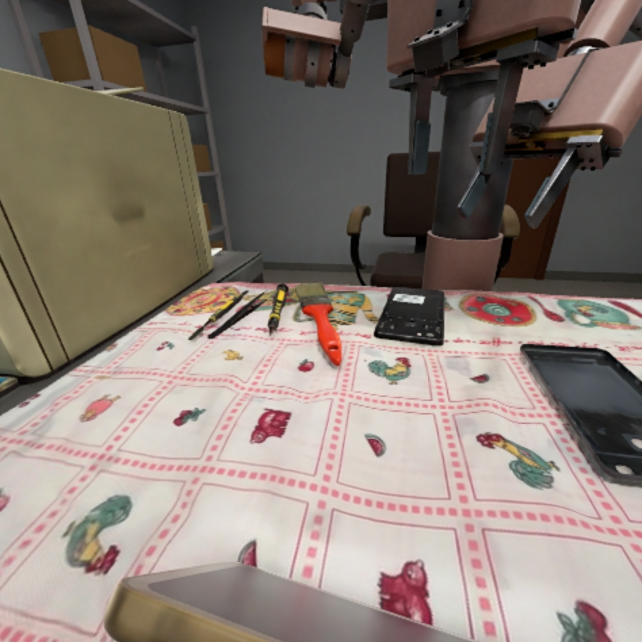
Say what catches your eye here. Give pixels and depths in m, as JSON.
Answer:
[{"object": "paint brush", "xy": [313, 306], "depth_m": 0.402}, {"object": "black tweezers", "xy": [232, 320], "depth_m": 0.393}]

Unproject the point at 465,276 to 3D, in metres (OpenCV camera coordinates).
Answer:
(0.348, -0.107, 0.765)

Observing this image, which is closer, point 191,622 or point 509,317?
point 191,622

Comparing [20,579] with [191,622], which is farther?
[20,579]

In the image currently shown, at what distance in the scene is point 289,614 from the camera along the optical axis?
0.325 ft

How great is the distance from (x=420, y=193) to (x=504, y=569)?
1.77m

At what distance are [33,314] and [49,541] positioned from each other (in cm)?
20.2

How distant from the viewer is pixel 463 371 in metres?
0.29

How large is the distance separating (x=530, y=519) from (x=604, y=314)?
33.3cm

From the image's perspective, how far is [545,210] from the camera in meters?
0.31

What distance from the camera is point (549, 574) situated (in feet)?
0.48

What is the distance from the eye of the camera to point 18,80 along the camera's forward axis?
265 millimetres

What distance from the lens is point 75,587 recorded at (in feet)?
0.51

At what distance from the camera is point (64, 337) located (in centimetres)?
32.0

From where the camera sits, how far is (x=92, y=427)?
24.5 cm

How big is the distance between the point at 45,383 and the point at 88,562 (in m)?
0.21

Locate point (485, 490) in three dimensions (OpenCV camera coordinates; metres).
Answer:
(0.093, 0.096, 0.183)

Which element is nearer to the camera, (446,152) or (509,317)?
(509,317)
